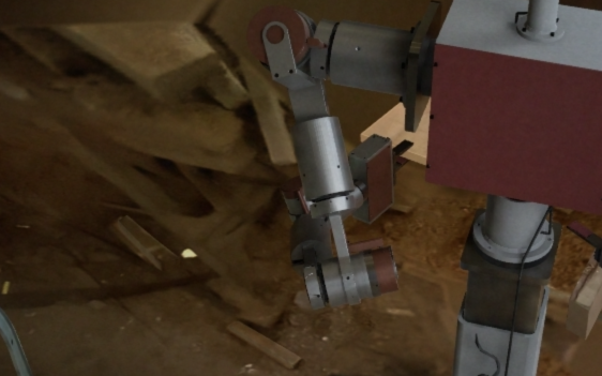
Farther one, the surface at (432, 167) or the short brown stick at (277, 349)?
short brown stick at (277, 349)
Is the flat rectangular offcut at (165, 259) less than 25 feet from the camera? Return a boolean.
True
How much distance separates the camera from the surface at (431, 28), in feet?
6.6
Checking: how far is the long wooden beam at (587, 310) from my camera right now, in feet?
7.8
